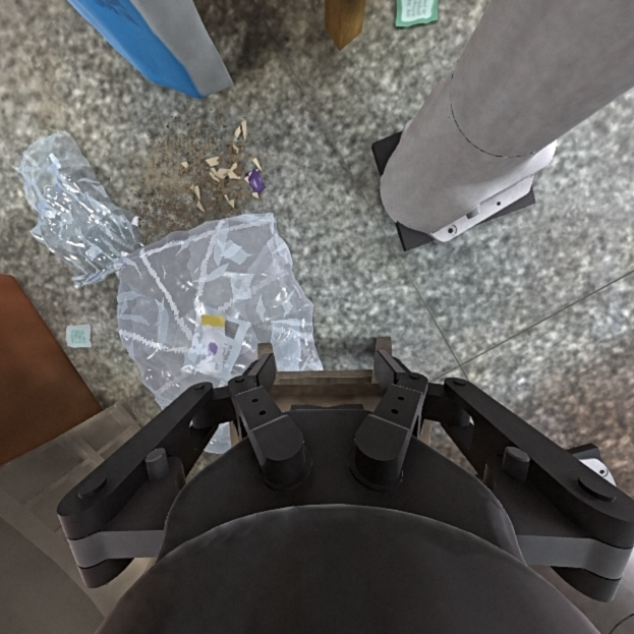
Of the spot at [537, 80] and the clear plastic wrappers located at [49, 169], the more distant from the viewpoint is the clear plastic wrappers located at [49, 169].
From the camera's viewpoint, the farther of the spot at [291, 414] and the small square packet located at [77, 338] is the small square packet located at [77, 338].
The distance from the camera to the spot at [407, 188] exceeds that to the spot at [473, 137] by 9.1cm.
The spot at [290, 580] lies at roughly 1.7cm from the camera.
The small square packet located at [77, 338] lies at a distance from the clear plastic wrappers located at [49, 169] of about 27.6cm.
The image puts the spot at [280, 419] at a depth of 6.2cm.
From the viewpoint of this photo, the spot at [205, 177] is 31.2cm away.
